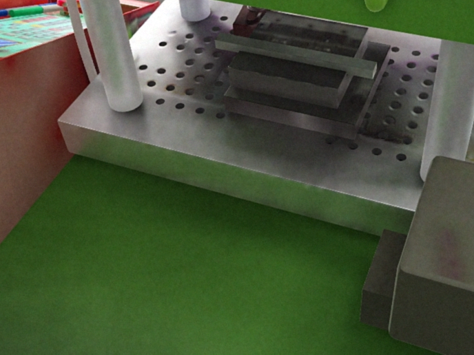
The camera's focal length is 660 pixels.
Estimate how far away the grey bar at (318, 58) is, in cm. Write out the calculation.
True size ≈ 18.3 cm
Opposite edges: (215, 39), (376, 70)
Size in the image = sqrt((376 - 215)^2 + (70 - 39)^2) = 164 px
Depth = focal length * true size / size in the image = 660 * 18.3 / 164 = 73.6 cm
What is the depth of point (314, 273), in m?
0.639
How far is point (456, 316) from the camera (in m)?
0.476
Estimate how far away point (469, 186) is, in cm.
51.7
